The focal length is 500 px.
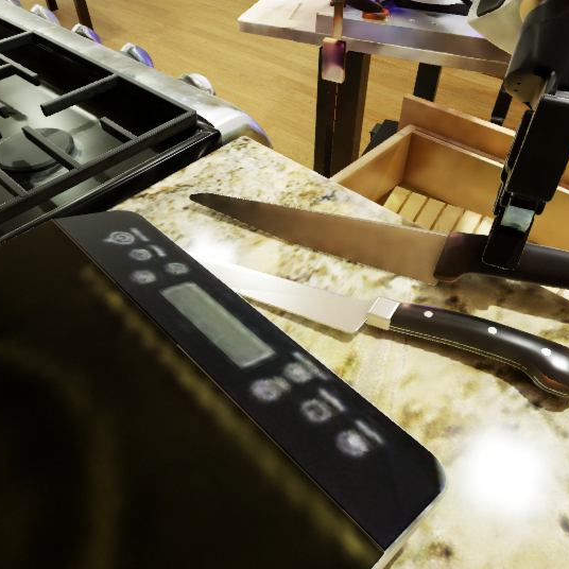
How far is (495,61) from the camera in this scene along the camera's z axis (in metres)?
0.798

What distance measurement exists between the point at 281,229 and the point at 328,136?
0.656m

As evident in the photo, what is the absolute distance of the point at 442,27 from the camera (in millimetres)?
815

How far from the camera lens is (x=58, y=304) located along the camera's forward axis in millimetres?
283

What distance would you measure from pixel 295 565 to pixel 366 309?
0.190 m

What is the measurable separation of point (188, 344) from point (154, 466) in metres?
0.069

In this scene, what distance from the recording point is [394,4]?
872 millimetres

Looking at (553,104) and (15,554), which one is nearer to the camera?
(15,554)

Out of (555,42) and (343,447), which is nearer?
(343,447)

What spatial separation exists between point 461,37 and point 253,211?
579 mm

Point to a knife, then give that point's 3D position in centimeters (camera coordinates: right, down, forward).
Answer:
(478, 337), at (12.2, 3.3, 32.2)

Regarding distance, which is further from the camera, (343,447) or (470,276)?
(470,276)

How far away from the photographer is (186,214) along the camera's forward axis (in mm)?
437

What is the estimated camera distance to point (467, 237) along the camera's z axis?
36.5 centimetres

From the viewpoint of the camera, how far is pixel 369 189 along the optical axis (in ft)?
2.241

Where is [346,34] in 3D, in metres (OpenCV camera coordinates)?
(0.106, -0.430, 0.867)

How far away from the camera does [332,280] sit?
1.249 feet

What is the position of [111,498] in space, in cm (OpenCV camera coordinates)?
(-7.4, 9.1, 20.7)
